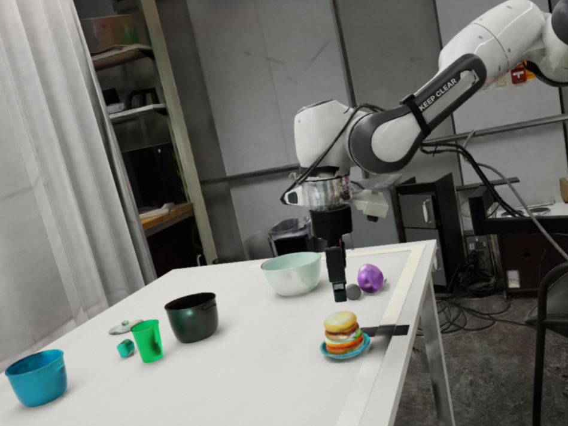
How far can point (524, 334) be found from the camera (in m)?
2.504

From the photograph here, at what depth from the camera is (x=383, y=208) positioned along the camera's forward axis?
87.2 centimetres

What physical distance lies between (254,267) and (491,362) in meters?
1.285

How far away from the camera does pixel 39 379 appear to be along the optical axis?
103.2 centimetres

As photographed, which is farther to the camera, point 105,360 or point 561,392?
point 561,392

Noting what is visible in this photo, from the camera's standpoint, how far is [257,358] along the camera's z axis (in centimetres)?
104.0

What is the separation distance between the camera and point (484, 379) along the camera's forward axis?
2212mm

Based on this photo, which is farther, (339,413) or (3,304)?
(3,304)

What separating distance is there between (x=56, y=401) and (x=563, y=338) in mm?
2199

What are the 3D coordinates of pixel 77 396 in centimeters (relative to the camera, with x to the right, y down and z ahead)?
(-40.2, 36.0, 105.0)

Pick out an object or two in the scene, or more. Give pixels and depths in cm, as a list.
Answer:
- mint green bowl (292, 271): 131.9 cm
- blue bowl (30, 379): 102.6 cm
- green cup (152, 343): 113.0 cm
- black chair (552, 304): 174.3 cm
- black pot (181, 313): 117.6 cm

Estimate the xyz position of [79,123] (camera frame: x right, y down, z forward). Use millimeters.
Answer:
(-798, -350, 2094)

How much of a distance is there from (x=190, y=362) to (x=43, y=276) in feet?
2.418

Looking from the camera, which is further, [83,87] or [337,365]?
[83,87]

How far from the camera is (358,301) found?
1216mm

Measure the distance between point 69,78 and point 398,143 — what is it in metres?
1.673

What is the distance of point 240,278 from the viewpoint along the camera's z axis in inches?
64.29

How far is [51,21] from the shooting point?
2042 millimetres
